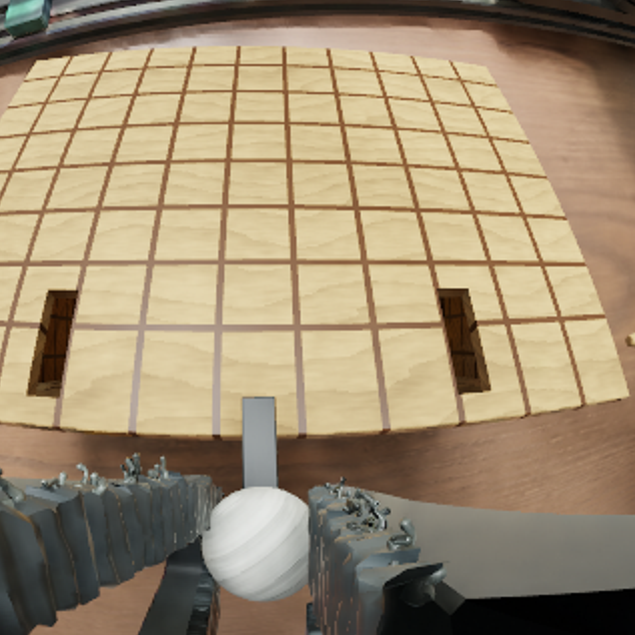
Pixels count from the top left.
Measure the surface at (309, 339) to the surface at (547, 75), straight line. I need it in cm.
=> roughly 25.2 cm
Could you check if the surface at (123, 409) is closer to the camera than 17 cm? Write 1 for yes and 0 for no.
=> 1
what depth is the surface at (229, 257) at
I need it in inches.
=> roughly 3.9 in
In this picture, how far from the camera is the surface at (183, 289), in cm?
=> roughly 9.3 cm
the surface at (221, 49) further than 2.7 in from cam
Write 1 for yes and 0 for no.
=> 1
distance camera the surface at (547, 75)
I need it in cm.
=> roughly 22.9 cm
